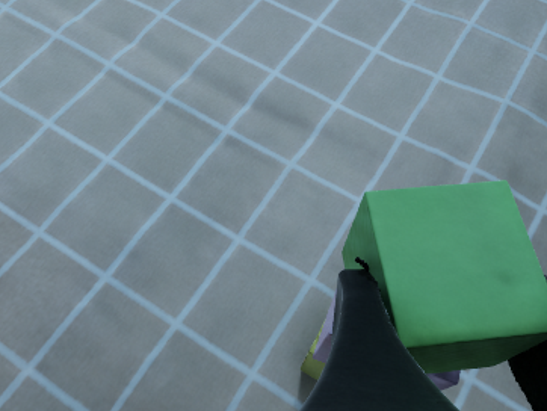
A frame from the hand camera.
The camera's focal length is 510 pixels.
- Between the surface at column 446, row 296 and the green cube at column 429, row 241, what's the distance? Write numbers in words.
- twelve millimetres
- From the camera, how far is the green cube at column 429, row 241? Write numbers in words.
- one hundred six millimetres
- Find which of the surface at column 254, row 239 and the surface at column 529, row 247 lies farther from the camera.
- the surface at column 254, row 239
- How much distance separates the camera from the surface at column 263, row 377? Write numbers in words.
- two hundred six millimetres
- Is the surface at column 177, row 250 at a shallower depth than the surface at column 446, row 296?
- no
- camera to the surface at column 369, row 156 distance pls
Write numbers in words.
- two hundred sixty-one millimetres
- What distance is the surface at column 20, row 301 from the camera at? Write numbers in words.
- two hundred twenty millimetres
